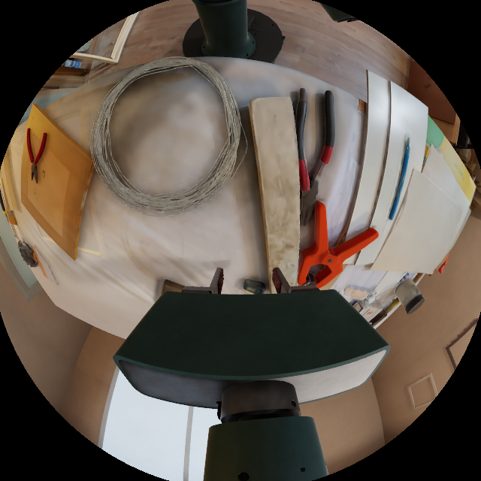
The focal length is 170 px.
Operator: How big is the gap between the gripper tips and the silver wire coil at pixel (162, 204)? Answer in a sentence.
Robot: The straight-line distance between the gripper tips and the silver wire coil at pixel (162, 204) is 0.140m.
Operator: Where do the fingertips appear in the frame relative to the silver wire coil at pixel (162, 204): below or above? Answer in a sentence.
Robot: The fingertips appear below the silver wire coil at pixel (162, 204) in the frame.
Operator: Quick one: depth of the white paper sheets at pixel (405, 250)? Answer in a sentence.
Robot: Seen from the camera, the white paper sheets at pixel (405, 250) lie at a depth of 0.247m.
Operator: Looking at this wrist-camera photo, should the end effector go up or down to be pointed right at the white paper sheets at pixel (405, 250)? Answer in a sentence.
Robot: In the wrist camera image, pointing straight at the white paper sheets at pixel (405, 250) requires the gripper to move up.
